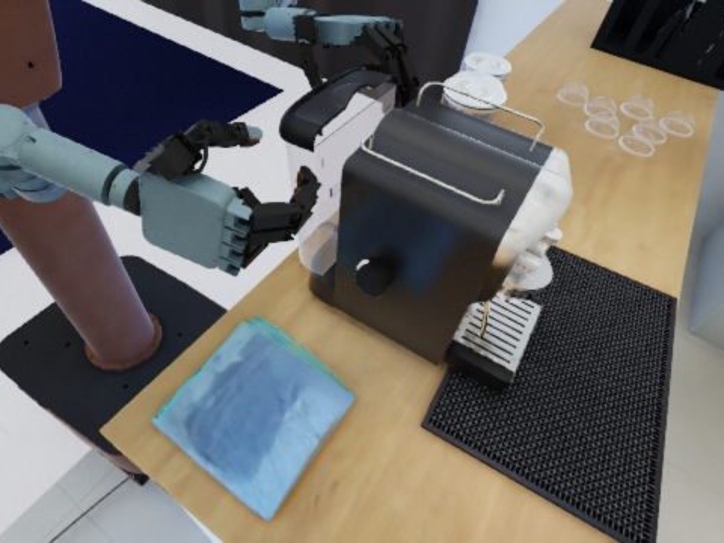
Input: At what distance from the camera does the black countertop organizer seen at (682, 52) appear?
Output: 134.5 cm.
Input: In terms of distance from the camera, does the surface at (55, 358) exceed the blue cleaning cloth seen at (269, 386)? Reply YES or NO.
Output: YES.
Input: What's the distance to the surface at (658, 411) from the camera position?
Output: 62.2 cm.
